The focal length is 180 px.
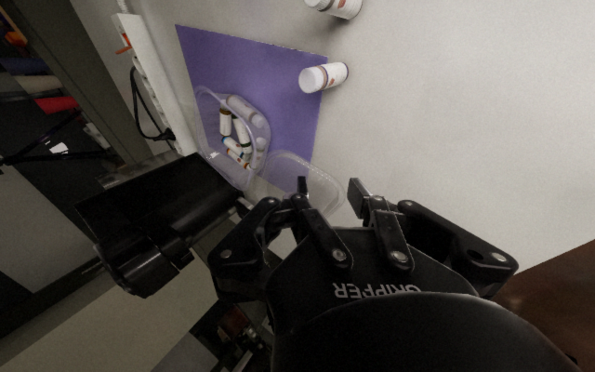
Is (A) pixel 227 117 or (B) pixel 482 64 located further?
(A) pixel 227 117

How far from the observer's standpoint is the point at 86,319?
3.474 feet

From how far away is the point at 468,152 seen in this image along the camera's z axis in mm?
185

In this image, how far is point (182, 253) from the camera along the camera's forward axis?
16.00 inches

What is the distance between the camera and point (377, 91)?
203 millimetres

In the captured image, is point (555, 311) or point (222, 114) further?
point (555, 311)

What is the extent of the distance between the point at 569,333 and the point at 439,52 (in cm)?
166.7

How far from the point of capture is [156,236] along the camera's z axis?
37.4cm

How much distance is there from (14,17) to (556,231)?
197.6 cm

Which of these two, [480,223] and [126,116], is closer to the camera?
[480,223]

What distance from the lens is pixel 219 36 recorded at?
0.29m

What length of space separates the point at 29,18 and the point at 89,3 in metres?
0.95

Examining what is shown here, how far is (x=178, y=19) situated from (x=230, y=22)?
5.66 inches

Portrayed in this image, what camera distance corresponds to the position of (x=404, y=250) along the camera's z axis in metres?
0.08

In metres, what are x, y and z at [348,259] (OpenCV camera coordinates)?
(0.020, 0.030, 0.071)

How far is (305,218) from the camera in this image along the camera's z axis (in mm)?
96

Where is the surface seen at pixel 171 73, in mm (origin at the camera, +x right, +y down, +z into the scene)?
(-306, -272, 430)
